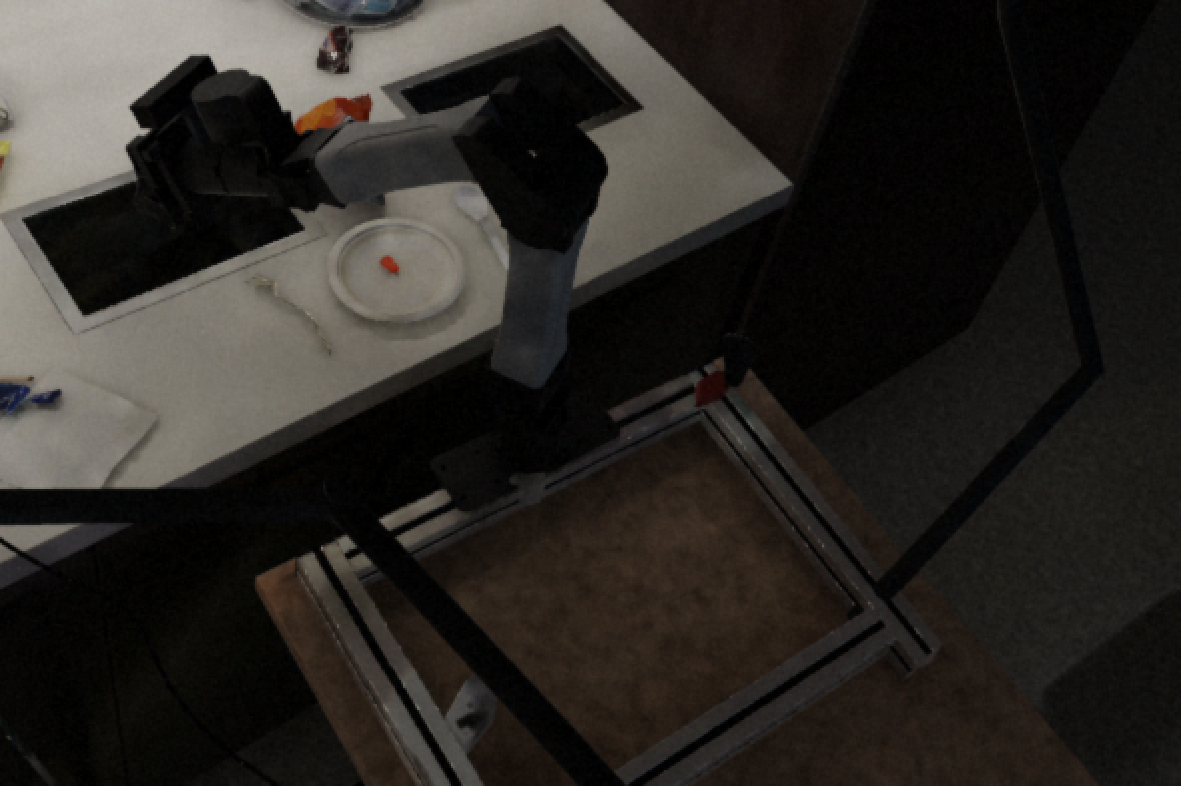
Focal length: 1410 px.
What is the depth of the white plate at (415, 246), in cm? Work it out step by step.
True size ≈ 14.8 cm
Edge pixels: (327, 270), (464, 270)
Size in the image = 464 − 327 = 137 px
Distance from the camera = focal length × true size ÷ size in the image = 1410 × 14.8 ÷ 137 = 152.3 cm
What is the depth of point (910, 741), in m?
1.385
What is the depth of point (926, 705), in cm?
141.6
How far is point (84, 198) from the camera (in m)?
1.556
